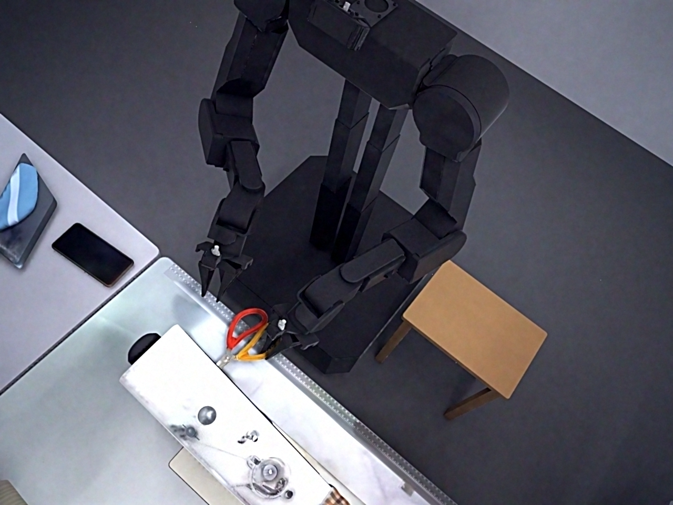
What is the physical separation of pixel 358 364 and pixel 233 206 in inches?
40.79

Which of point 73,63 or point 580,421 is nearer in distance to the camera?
point 580,421

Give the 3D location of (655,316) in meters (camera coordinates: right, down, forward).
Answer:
(1.312, 0.263, 2.107)

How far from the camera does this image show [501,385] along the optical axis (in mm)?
1409

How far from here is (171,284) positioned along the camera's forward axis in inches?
42.97

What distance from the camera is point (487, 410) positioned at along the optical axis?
72.07 inches

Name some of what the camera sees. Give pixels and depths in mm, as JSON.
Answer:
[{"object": "dark grey box", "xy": [27, 230], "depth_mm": 1073}, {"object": "black phone", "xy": [90, 250], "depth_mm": 1091}, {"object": "white sewing machine", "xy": [218, 441], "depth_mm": 759}]

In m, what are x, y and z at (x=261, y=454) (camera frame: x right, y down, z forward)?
(-0.111, 0.299, 0.760)

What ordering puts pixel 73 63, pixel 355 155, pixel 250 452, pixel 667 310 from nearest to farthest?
pixel 250 452, pixel 355 155, pixel 667 310, pixel 73 63

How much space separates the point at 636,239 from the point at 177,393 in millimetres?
2190

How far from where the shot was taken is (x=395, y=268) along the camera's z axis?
105.5 centimetres

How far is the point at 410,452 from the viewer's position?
1.73 m

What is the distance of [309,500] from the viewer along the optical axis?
74.2 cm

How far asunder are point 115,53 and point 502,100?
2.08 metres

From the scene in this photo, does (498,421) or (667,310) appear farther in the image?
(667,310)

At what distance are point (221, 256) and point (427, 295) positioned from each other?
743 millimetres

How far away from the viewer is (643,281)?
2177 mm

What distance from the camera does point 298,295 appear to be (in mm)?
976
